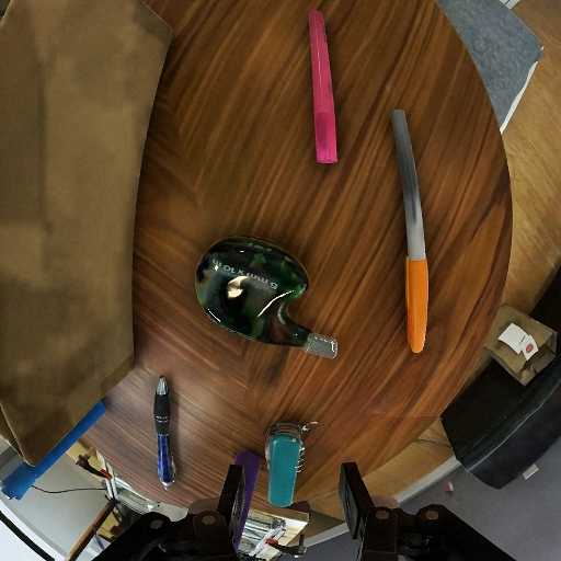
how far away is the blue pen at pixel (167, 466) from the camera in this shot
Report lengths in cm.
Estimated at 18.3 centimeters.
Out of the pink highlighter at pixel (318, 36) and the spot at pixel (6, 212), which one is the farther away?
It would be the pink highlighter at pixel (318, 36).
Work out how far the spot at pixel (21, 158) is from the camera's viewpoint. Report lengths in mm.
It's 60 millimeters away.
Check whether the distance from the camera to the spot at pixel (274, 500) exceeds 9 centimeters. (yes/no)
Yes.
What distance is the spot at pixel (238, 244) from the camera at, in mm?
Maybe 126 millimeters.
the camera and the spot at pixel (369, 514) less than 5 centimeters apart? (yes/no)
No.
